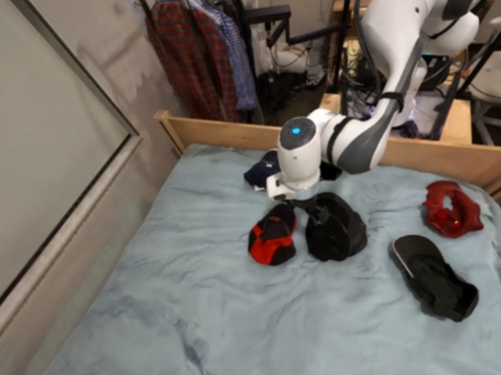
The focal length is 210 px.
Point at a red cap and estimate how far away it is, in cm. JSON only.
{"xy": [465, 211], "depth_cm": 75.0}
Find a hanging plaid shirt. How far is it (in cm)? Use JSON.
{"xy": [185, 48], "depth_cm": 108.1}
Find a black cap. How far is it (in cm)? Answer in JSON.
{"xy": [449, 297], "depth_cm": 66.2}
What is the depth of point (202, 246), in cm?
90.3
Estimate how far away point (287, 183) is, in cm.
47.9
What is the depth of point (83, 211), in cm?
117.1
